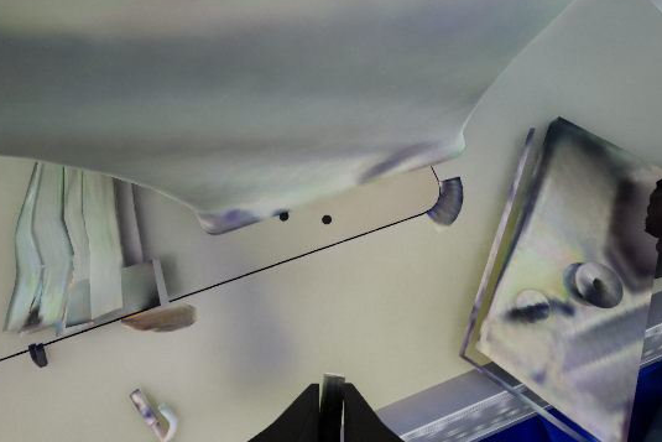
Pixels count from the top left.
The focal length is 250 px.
* **Wrist image vertical direction from the gripper's centerline for the small metallic hooked rod seen at (163, 437):** Down.
* **the small metallic hooked rod seen at (163, 437) distance along gripper axis:** 2.8 cm.
* **gripper lateral delta to the flat rectangular slab seen at (592, 354):** 11.8 cm right.
* **end effector lateral offset to the small metallic hooked rod seen at (163, 437):** 7.4 cm left.
